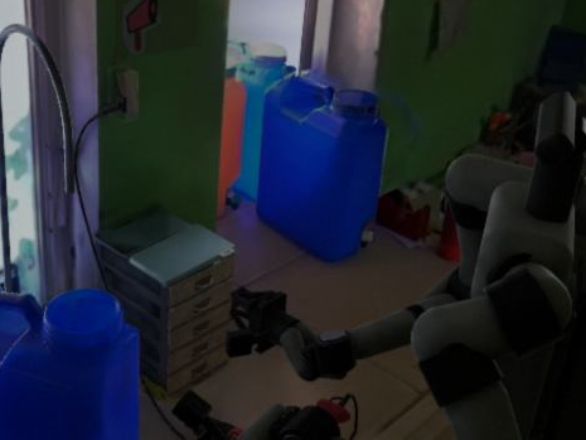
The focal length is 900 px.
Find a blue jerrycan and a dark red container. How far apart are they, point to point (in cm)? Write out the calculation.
Blue jerrycan: pixel (323, 163), depth ~ 212.3 cm
Dark red container: pixel (410, 223), depth ~ 236.8 cm
Gap in the image plane ~ 28.0 cm
Depth gap = 236.8 - 212.3 = 24.5 cm
Total distance = sqrt(gap in the image plane**2 + depth gap**2) = sqrt(28.0**2 + 24.5**2) = 37.2 cm
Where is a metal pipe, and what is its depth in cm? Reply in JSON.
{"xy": [68, 140], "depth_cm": 118.5}
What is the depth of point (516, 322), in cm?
105.5
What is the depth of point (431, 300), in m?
1.568
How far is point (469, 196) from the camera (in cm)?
137.5
